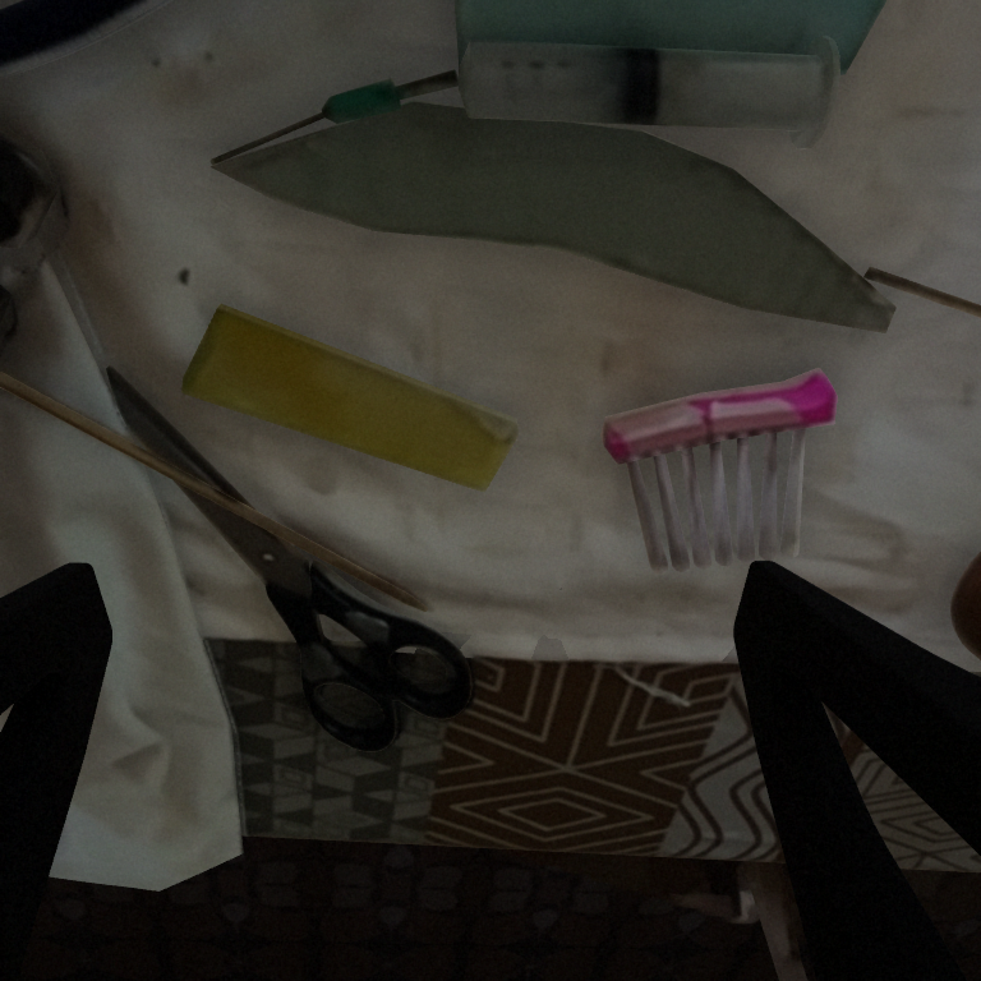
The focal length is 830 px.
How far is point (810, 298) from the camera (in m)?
0.231
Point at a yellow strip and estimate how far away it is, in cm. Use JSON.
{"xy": [394, 417], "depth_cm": 24.6}
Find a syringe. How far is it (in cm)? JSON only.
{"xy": [745, 105], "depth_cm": 18.7}
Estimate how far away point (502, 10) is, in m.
0.188
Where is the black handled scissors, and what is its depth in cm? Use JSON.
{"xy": [272, 557], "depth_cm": 27.4}
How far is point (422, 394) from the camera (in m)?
0.243
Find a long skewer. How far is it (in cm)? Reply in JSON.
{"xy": [144, 455], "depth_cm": 23.9}
